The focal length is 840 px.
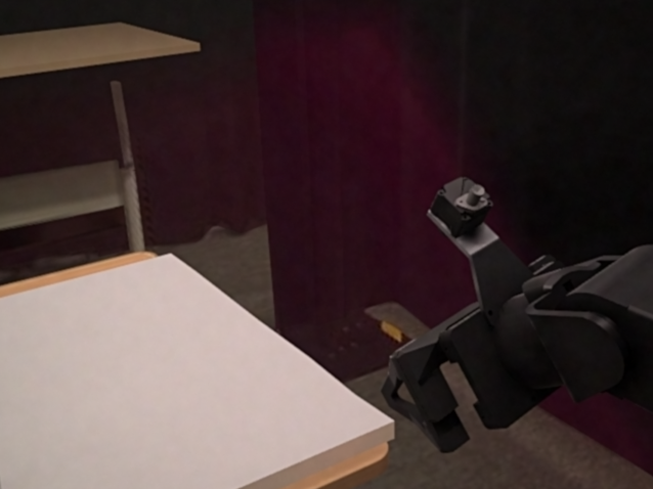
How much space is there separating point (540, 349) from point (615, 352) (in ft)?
0.196

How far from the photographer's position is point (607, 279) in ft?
1.371

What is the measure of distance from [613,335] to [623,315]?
0.010 meters

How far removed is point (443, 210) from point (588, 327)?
12.2 centimetres

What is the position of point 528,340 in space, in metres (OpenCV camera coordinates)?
(0.112, 0.053, 0.464)

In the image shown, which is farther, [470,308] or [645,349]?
[470,308]

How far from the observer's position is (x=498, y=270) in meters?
0.501

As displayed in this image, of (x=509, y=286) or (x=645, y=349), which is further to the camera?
(x=509, y=286)

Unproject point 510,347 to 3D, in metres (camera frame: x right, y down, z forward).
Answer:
(0.105, 0.058, 0.478)

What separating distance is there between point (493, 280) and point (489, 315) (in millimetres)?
22

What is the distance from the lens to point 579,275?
0.466m

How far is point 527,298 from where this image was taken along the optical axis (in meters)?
0.468

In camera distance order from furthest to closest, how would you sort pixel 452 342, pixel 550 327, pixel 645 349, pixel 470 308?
1. pixel 470 308
2. pixel 452 342
3. pixel 550 327
4. pixel 645 349

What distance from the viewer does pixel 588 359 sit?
1.371ft

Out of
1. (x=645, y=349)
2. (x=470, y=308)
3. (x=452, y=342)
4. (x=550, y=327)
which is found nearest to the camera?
(x=645, y=349)

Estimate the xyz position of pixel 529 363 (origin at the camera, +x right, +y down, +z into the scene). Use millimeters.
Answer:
(114, 67, 469)

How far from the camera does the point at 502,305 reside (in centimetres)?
49.6

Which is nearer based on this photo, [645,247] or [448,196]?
[645,247]

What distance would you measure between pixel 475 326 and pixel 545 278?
0.051 m

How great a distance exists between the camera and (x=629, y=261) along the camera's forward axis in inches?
16.94

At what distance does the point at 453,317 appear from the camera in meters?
0.513

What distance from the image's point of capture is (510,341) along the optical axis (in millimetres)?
478
